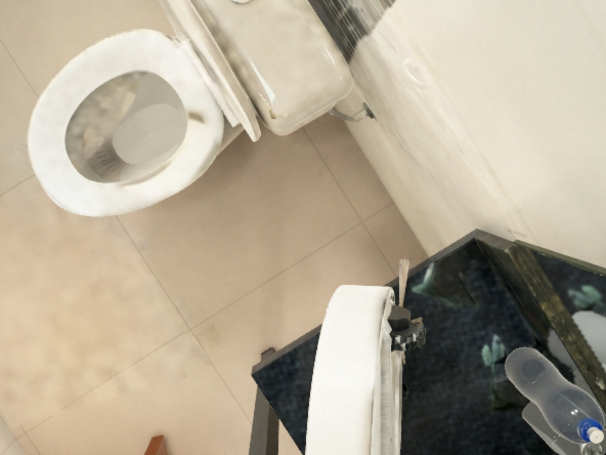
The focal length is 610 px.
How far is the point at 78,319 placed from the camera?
1782mm

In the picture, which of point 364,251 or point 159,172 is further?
point 364,251

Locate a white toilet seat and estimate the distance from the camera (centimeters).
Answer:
[186, 84], 130.4 centimeters

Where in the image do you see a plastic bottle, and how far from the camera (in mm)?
(566,400), 792 mm

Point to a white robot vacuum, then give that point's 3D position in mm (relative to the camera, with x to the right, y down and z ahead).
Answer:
(361,367), at (62, 147, 649)

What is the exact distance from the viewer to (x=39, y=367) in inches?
70.64

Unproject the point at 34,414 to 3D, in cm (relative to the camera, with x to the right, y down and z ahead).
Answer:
(-81.4, 56.6, 181.0)

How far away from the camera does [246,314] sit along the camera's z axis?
5.891 ft

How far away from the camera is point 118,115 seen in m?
1.518

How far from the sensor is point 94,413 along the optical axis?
1.815m

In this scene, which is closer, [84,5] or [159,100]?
[159,100]

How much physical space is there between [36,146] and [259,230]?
2.240ft

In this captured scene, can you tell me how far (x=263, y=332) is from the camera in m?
1.803

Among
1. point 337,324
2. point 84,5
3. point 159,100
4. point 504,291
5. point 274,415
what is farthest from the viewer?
point 84,5

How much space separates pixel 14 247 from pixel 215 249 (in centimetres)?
59.6

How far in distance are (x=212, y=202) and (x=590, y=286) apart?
125.0 cm

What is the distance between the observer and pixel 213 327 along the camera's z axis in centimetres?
179.7

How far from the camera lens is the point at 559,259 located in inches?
27.05

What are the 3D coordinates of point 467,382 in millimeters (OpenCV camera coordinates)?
(258, 244, 979)

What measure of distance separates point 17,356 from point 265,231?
0.837 m
